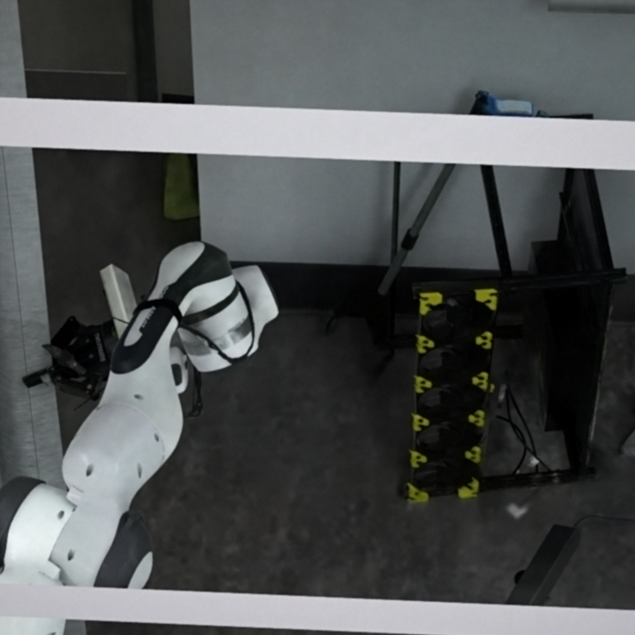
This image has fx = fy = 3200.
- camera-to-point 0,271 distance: 4.1 m
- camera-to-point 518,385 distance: 6.0 m
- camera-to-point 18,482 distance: 4.0 m
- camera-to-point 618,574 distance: 5.8 m
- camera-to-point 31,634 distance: 3.9 m
